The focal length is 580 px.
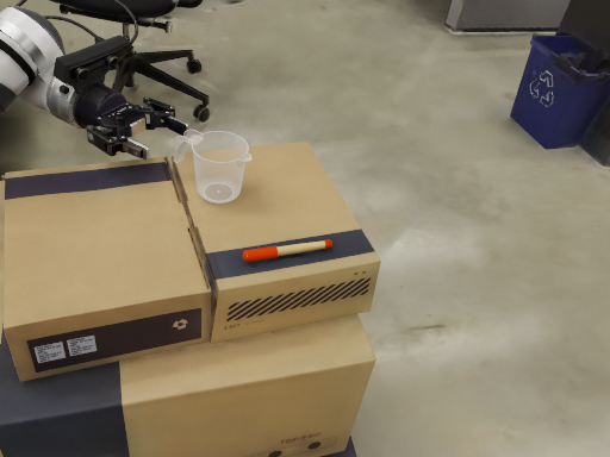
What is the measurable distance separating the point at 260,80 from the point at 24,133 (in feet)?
3.478

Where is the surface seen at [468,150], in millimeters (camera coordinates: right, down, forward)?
(706, -336, 2512)

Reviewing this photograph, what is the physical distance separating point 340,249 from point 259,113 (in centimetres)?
174.1

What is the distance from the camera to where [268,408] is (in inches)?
33.37

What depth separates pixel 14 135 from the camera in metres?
2.129

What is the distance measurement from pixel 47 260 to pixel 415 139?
1977 millimetres

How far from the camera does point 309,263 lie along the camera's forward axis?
818mm

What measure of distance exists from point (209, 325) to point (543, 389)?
1172 millimetres

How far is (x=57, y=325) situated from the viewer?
70.0 cm

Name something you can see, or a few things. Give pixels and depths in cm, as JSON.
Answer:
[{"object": "office chair", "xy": [125, 76], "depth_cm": 227.5}, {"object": "clear plastic cup", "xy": [219, 160], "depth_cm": 91.5}, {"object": "recycling bin", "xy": [576, 77], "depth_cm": 234.3}, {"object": "marker", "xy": [292, 249], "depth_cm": 81.7}, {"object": "cardboard box", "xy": [128, 294], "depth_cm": 73.4}]

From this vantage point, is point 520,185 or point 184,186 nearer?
point 184,186

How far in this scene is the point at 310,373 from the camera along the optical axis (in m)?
0.817

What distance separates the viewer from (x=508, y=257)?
201.1cm

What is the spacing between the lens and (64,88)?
35.73 inches

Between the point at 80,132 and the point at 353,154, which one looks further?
the point at 353,154

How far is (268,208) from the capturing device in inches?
35.32

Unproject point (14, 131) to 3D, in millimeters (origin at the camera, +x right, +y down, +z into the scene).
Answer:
(-1067, -357, 2145)
